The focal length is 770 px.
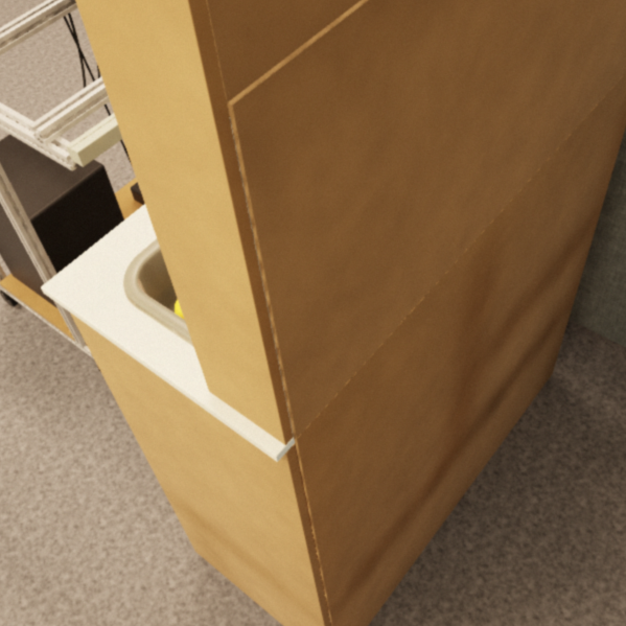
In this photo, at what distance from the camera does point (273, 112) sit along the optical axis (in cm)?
36.3

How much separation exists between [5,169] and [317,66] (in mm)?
1018

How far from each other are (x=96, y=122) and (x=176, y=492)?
120.4 cm

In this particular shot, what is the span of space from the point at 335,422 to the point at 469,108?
262 mm

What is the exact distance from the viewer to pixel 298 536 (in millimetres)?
717

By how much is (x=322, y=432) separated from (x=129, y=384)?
0.790 feet

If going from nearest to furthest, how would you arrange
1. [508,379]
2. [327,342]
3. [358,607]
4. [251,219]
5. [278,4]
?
[278,4] → [251,219] → [327,342] → [358,607] → [508,379]

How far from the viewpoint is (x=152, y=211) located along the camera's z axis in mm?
446

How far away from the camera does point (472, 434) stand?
1.05 metres

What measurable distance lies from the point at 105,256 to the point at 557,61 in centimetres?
42.8

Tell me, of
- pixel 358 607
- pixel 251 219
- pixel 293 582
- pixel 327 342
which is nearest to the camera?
pixel 251 219

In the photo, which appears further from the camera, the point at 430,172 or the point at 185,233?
the point at 430,172

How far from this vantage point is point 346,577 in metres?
0.88

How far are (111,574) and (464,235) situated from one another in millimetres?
827

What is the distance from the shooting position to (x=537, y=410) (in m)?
1.30

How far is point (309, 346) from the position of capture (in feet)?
1.69

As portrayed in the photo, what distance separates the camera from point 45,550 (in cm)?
120.9

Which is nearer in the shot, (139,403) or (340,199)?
(340,199)

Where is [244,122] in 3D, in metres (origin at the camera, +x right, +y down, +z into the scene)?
(-0.031, -0.087, 0.350)

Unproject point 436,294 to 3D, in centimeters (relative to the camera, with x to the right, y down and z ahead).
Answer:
(10.7, -1.6, 66.6)

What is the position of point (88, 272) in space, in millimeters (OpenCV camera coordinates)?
(-204, -37, 694)

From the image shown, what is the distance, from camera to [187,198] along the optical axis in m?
0.41

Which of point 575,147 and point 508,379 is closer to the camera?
point 575,147
